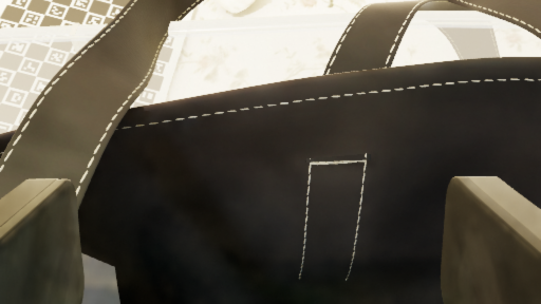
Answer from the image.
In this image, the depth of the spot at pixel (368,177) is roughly 252 millimetres.
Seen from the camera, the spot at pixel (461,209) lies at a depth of 88 millimetres.
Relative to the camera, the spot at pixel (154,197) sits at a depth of 270 millimetres.
